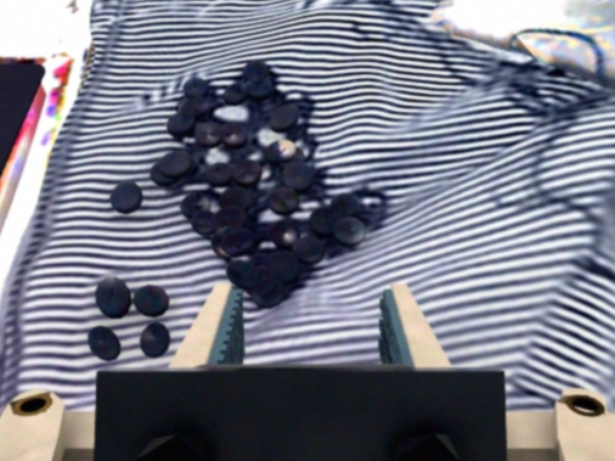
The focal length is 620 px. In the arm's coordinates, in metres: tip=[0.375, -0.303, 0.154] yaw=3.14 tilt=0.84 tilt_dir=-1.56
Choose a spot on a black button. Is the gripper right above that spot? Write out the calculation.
Black button: at (128, 203)
Spot straight below the gripper: (315, 394)
Error right in the image ≈ -0.085 m
Error up in the image ≈ 0.089 m
Image right, in the arm's axes = (cos(yaw), sin(yaw)) = (cos(3.14), sin(3.14)) = (-1.000, 0.002)
Image up, in the arm's axes = (-sin(yaw), cos(yaw)) = (-0.002, -1.000)
Move = error right × image right + error up × image up = -0.085 × (-1.000, 0.002) + 0.089 × (-0.002, -1.000) = (0.085, -0.089) m
New position = tip + move = (0.375, -0.303) + (0.085, -0.089) = (0.460, -0.392) m
Distance to move = √(0.085² + (-0.089)²) = 0.123 m
Lined up (within 0.02 m)? 0.123 ≥ 0.02, so no
